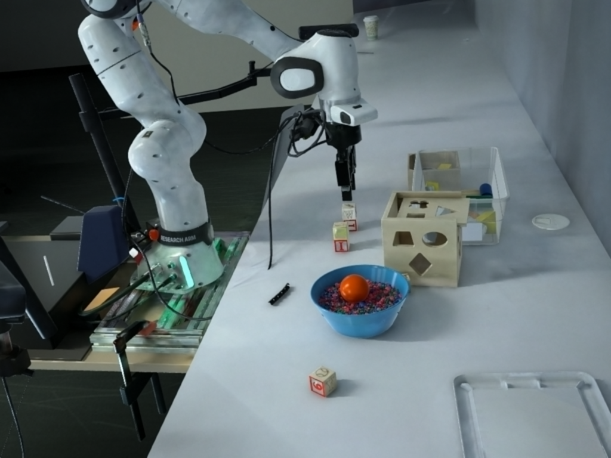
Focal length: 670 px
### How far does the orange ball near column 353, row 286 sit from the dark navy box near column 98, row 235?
65 centimetres

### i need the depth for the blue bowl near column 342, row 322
113 centimetres

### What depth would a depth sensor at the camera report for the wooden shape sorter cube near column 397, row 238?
138 centimetres

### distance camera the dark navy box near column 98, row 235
151 centimetres

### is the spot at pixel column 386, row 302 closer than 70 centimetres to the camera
nope

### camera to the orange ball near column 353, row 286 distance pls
117 centimetres

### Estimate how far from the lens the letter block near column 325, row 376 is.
103 centimetres

